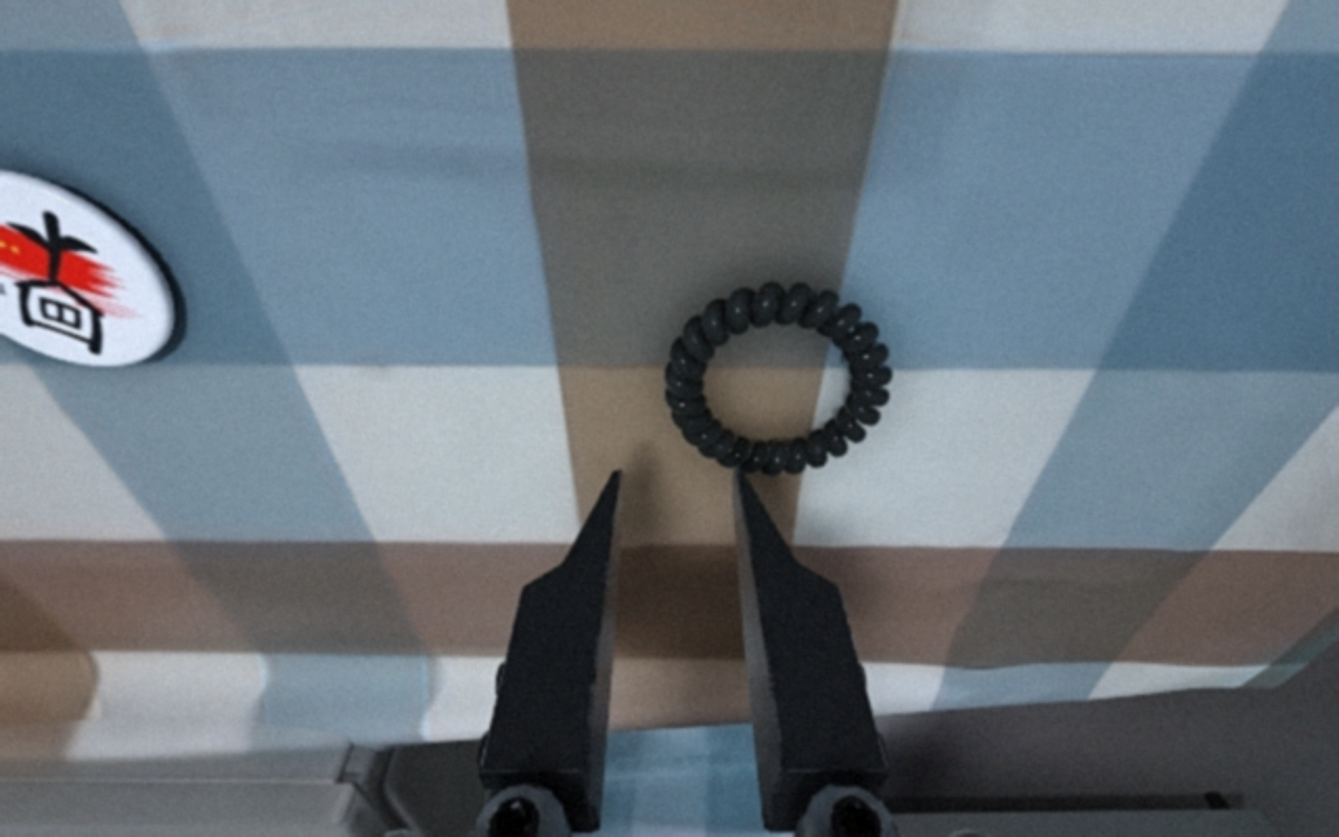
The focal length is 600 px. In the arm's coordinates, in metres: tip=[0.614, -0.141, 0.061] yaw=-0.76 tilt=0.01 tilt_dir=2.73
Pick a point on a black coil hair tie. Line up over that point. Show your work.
Black coil hair tie: at (758, 306)
Going straight down, the gripper lands at: (677, 410)
Offset right in the picture ≈ 0.017 m
Offset up in the picture ≈ 0.027 m
Picture right, in the arm's axes = (cos(yaw), sin(yaw)) = (cos(-0.76), sin(-0.76)) = (0.725, -0.689)
Picture up, in the arm's axes = (-sin(yaw), cos(yaw)) = (0.689, 0.725)
Move = offset right × picture right + offset up × picture up = 0.017 × (0.725, -0.689) + 0.027 × (0.689, 0.725) = (0.031, 0.008) m
Goal = tip + move = (0.614, -0.141) + (0.031, 0.008) = (0.645, -0.133) m
Distance to move = √(0.031² + 0.008²) = 0.032 m
Lined up to begin with (within 0.02 m)? 0.032 ≥ 0.02, so no
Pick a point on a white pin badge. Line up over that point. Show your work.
White pin badge: at (67, 314)
Going straight down, the gripper lands at: (677, 410)
Offset right in the picture ≈ -0.132 m
Offset up in the picture ≈ 0.022 m
Picture right, in the arm's axes = (cos(yaw), sin(yaw)) = (cos(-0.76), sin(-0.76)) = (0.725, -0.689)
Picture up, in the arm's axes = (-sin(yaw), cos(yaw)) = (0.689, 0.725)
Move = offset right × picture right + offset up × picture up = -0.132 × (0.725, -0.689) + 0.022 × (0.689, 0.725) = (-0.081, 0.107) m
Goal = tip + move = (0.614, -0.141) + (-0.081, 0.107) = (0.533, -0.034) m
Distance to move = √((-0.081)² + 0.107²) = 0.134 m
Lined up to begin with (within 0.02 m)? 0.134 ≥ 0.02, so no
